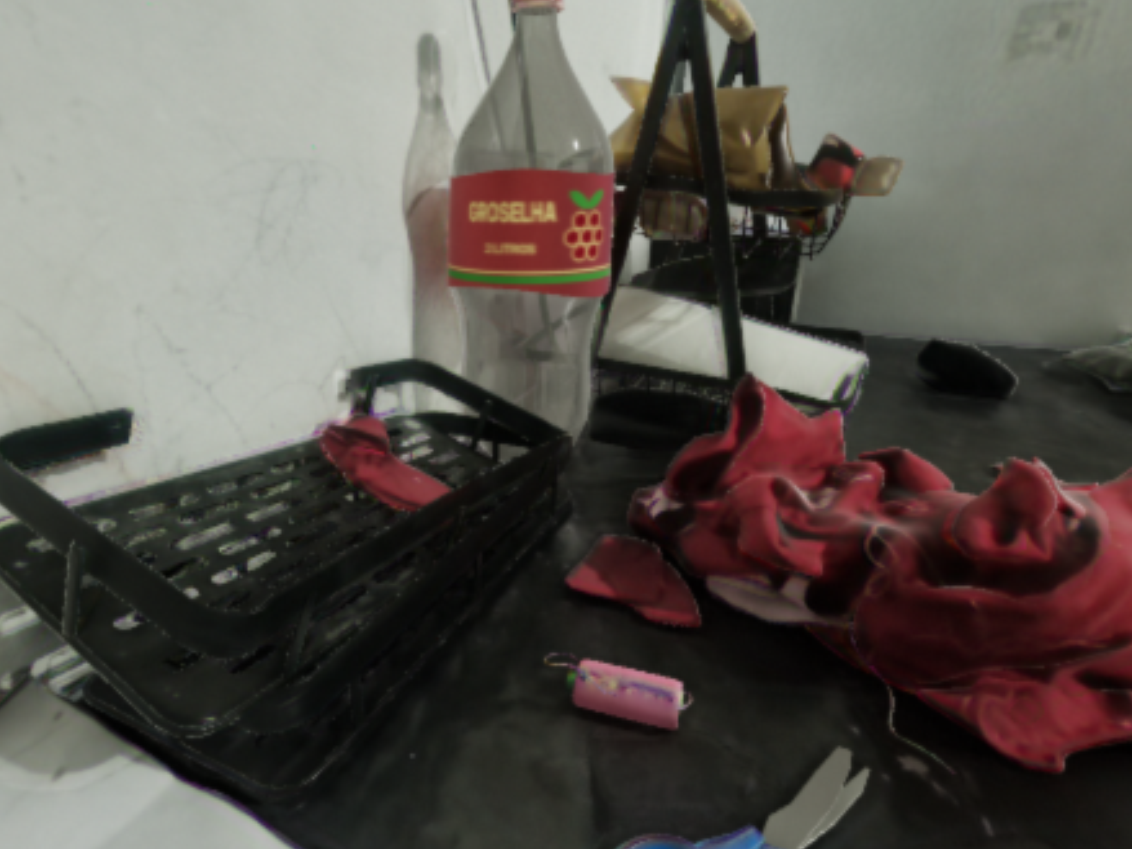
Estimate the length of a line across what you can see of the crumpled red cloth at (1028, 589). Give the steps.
True size ≈ 12.2 cm
Opposite edges: (991, 748), (1055, 480)
Size in pixels = √((1055 - 991)² + (748 - 480)²) = 276 px
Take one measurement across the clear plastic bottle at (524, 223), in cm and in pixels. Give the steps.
True size ≈ 11.6 cm
Opposite edges: (448, 220), (613, 228)
Size in pixels = √((613 - 448)² + (228 - 220)²) = 165 px
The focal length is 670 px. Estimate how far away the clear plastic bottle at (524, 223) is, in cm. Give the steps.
Depth = focal length × true size / size in pixels = 670 × 11.6 / 165 = 47.1 cm
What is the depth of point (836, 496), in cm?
39.2
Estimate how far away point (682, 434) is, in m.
0.50
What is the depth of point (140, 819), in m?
0.23
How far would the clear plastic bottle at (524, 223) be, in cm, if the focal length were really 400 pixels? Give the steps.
Depth = focal length × true size / size in pixels = 400 × 11.6 / 165 = 28.1 cm
